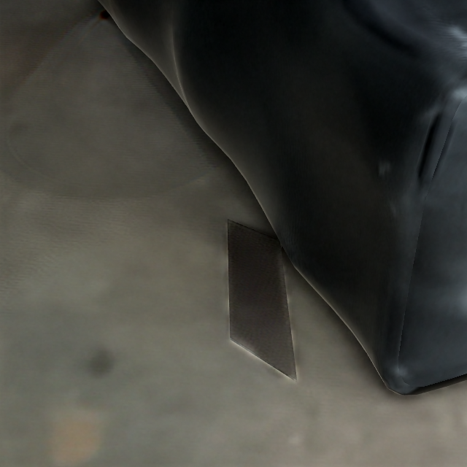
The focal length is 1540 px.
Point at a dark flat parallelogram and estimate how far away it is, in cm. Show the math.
Pixel: (252, 314)
Edge pixels: (229, 304), (286, 297)
Size in pixels = sqrt((286 - 229)^2 + (304 - 297)^2) = 57 px
Actual size: about 1.9 cm
Distance from the camera = focal length * actual size / size in pixels = 1540 * 1.9 / 57 = 51.3 cm
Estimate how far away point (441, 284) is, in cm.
43.7
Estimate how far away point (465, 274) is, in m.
0.439
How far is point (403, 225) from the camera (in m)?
0.422
